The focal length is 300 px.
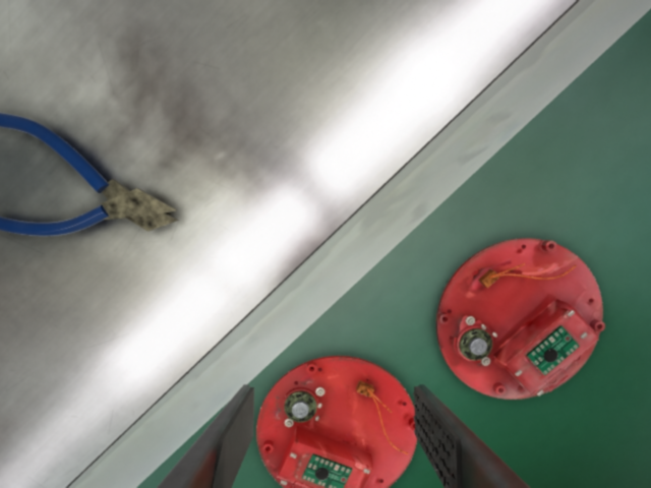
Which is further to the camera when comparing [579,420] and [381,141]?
[579,420]

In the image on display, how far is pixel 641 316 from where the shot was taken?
0.781 ft

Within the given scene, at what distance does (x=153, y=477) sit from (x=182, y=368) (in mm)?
100

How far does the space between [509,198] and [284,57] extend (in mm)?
190

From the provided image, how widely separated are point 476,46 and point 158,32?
21.7cm

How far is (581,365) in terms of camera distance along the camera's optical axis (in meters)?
0.235

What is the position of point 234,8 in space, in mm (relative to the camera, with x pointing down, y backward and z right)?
(-158, -201, -61)

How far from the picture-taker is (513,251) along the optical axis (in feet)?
0.732

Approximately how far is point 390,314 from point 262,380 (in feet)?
0.368

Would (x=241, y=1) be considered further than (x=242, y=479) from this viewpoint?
No

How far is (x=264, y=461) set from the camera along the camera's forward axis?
23.8 centimetres

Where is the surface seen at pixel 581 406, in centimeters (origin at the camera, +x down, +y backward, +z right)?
(13.2, -24.6, 20.8)

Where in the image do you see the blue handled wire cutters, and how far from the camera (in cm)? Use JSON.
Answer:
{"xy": [144, 216], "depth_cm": 20.6}

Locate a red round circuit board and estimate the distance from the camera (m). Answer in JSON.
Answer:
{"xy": [524, 299], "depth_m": 0.228}

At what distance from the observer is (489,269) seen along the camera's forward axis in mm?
223

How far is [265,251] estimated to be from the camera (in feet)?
0.725

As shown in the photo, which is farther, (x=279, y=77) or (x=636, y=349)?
(x=636, y=349)

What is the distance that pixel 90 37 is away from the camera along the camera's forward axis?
0.200m

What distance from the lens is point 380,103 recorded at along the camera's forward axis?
0.211 meters
